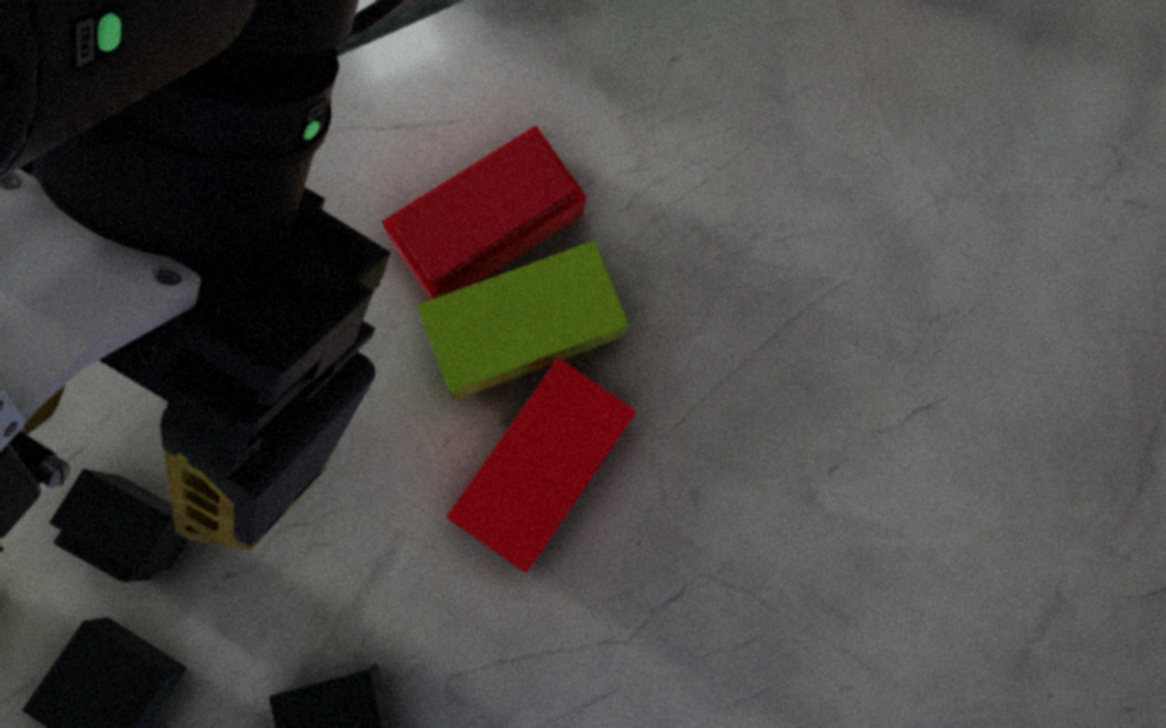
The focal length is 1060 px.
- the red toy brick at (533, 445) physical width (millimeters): 32
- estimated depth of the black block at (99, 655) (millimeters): 329
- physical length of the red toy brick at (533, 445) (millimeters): 64
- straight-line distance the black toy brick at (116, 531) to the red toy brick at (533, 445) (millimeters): 132
